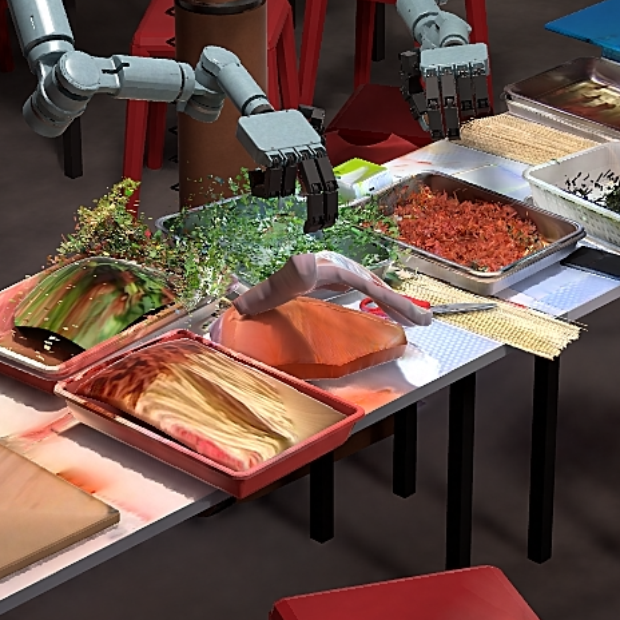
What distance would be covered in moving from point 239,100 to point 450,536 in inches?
31.64

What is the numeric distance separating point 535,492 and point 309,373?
0.695 metres

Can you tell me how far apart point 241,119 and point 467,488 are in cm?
72.1

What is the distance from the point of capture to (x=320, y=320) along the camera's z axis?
394.9 centimetres

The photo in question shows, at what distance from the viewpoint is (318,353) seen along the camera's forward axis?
12.843ft

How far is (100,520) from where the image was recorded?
3.551m

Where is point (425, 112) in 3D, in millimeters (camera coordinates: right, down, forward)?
(187, -319, 4309)

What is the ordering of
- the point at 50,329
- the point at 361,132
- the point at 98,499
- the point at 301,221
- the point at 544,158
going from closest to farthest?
1. the point at 98,499
2. the point at 50,329
3. the point at 301,221
4. the point at 544,158
5. the point at 361,132

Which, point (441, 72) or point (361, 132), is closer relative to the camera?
point (441, 72)

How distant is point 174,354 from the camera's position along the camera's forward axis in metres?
3.857

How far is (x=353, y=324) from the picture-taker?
13.036ft

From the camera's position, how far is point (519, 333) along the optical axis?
405.6 centimetres

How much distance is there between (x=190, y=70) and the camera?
413.7 cm

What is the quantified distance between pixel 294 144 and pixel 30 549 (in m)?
0.837

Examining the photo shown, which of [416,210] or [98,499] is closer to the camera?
[98,499]

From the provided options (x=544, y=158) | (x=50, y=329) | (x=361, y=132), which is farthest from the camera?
(x=361, y=132)

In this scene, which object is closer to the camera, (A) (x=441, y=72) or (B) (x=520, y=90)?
(A) (x=441, y=72)

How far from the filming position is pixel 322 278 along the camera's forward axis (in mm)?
3876

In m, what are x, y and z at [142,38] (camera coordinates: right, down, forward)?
(-0.349, -0.566, 5.535)

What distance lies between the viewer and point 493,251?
430.7cm

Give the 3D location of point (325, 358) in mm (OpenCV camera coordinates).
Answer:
(23, 72, 3912)

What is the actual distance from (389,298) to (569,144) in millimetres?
946

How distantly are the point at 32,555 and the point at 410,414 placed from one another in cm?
128.4
